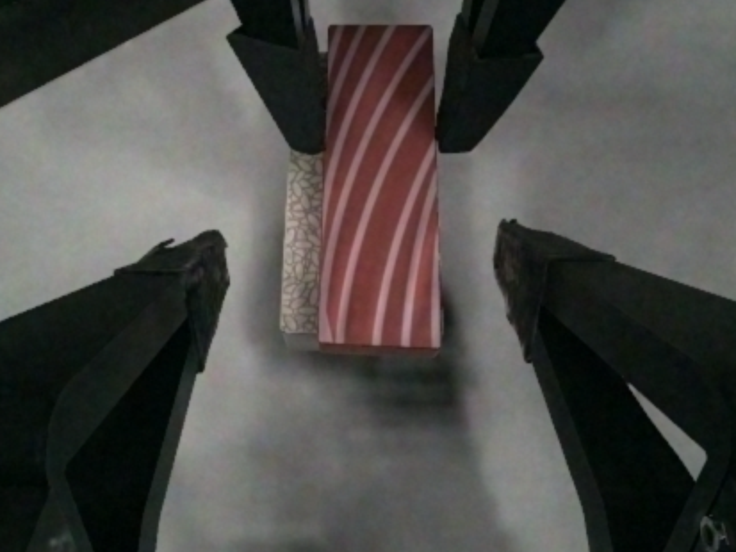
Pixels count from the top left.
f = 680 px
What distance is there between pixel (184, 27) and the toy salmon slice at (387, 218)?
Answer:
10.0 cm
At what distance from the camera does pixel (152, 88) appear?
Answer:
19.0 cm
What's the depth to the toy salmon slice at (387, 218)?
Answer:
14.2 cm
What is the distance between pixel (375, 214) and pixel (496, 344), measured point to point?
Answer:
5.2 cm
